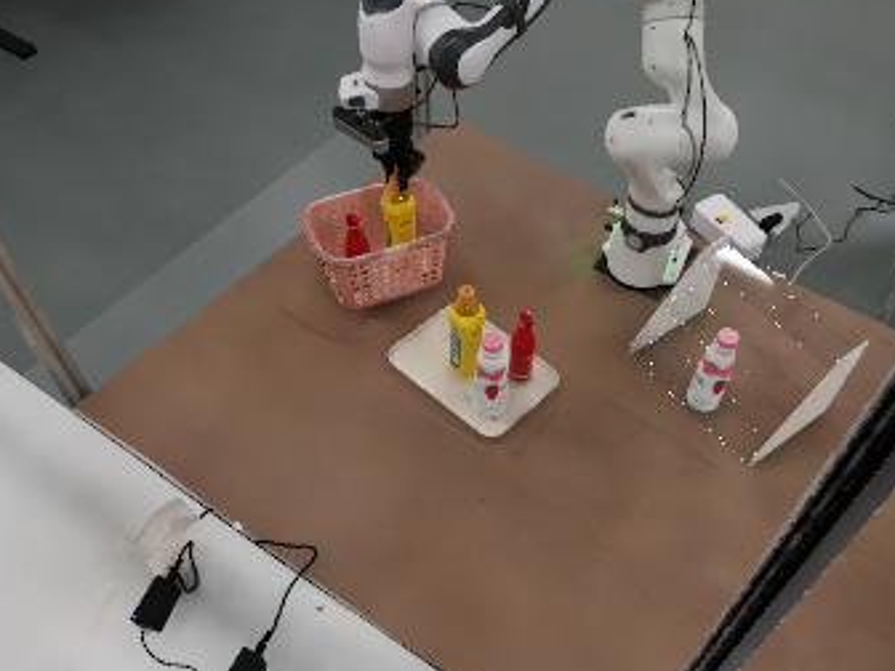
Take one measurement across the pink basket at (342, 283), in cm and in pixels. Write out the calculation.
Actual size ≈ 23.3 cm
Edge pixels: (366, 186), (402, 295)
Size in the image = √((402 − 366)² + (295 − 186)²) = 115 px
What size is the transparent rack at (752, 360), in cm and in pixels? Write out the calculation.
Actual size ≈ 38.2 cm
Edge pixels: (669, 292), (821, 412)
Size in the image = √((821 − 669)² + (412 − 292)²) = 194 px
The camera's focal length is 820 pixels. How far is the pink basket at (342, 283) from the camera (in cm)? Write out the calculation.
Distance from the camera = focal length × actual size ÷ size in the image = 820 × 23.3 ÷ 115 = 166.1 cm
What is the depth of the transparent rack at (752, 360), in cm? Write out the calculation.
Distance from the camera = focal length × actual size ÷ size in the image = 820 × 38.2 ÷ 194 = 161.5 cm
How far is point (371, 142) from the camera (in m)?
1.41
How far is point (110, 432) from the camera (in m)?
1.52
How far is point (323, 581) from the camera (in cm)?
138.9
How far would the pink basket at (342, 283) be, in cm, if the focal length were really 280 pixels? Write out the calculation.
Distance from the camera = focal length × actual size ÷ size in the image = 280 × 23.3 ÷ 115 = 56.7 cm
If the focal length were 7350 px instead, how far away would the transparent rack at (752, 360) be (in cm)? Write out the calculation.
Distance from the camera = focal length × actual size ÷ size in the image = 7350 × 38.2 ÷ 194 = 1447.3 cm
